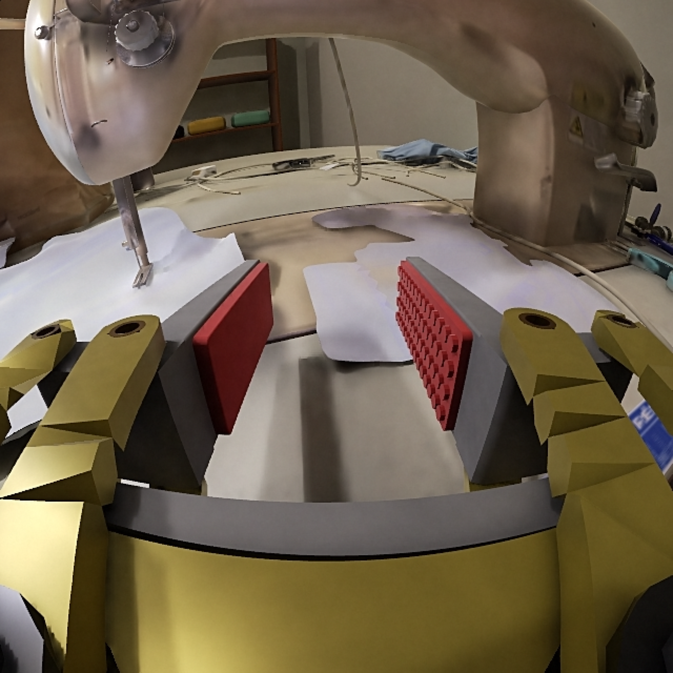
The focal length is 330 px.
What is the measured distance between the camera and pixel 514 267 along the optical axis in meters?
0.168

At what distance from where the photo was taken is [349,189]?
14.20 inches

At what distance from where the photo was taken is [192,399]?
0.051 m

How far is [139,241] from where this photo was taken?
0.592 feet

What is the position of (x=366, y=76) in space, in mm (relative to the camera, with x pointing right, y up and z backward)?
(148, 1282, -1284)

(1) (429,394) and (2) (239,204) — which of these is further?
(2) (239,204)

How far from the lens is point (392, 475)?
0.269 ft

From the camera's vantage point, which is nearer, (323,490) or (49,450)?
(49,450)

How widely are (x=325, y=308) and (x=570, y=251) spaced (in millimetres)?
212

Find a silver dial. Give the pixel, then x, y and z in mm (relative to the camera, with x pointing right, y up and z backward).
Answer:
(643,120), at (247, 174, -143)

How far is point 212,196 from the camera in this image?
389 millimetres

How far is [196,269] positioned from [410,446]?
14.6cm

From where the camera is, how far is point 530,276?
0.525ft

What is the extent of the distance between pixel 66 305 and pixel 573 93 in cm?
35.4

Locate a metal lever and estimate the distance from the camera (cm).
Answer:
(640, 182), 19.4 cm

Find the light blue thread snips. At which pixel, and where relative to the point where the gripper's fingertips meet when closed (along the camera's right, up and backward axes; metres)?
[650,263], offset (0.266, 0.048, -0.080)

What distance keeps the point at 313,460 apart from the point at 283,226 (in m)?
0.208

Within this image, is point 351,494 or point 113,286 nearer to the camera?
point 351,494

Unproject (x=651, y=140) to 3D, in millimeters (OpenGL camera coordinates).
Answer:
(272, 169, -157)

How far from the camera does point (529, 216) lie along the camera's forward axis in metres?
0.215
